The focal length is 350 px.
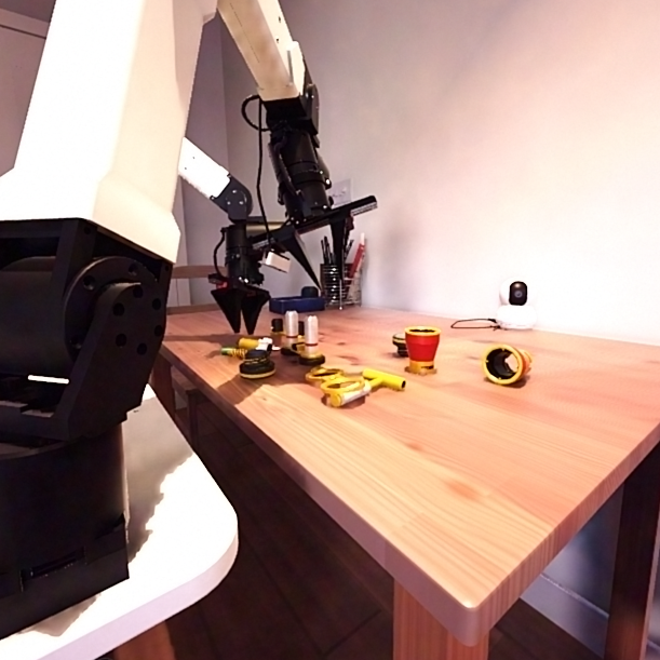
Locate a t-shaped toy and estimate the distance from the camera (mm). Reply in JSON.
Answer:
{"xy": [392, 382], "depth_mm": 454}

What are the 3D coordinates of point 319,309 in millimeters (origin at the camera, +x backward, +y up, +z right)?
(-1190, 74, -38)

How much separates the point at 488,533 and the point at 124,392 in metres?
0.220

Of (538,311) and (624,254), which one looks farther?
(538,311)

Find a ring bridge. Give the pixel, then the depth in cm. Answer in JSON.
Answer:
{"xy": [331, 380], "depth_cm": 44.4}

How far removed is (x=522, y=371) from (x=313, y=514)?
1.098 meters

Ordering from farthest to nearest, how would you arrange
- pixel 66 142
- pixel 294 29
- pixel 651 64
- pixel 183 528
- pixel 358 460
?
pixel 294 29
pixel 651 64
pixel 358 460
pixel 183 528
pixel 66 142

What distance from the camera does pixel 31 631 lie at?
0.480ft

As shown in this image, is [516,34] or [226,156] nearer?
[516,34]

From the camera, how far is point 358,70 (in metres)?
1.210

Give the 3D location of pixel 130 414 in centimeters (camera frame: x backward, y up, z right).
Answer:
(-35.1, -8.3, -20.0)

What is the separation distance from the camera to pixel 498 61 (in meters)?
0.838

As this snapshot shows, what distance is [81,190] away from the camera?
5.61 inches

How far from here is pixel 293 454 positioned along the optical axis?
31.0cm

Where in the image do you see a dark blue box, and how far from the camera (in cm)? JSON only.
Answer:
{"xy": [279, 305], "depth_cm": 112.3}

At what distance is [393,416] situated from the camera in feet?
1.248

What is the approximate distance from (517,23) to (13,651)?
1203mm

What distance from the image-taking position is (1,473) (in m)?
0.133

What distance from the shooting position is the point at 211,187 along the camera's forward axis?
619 mm

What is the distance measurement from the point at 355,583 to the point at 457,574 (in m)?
1.028
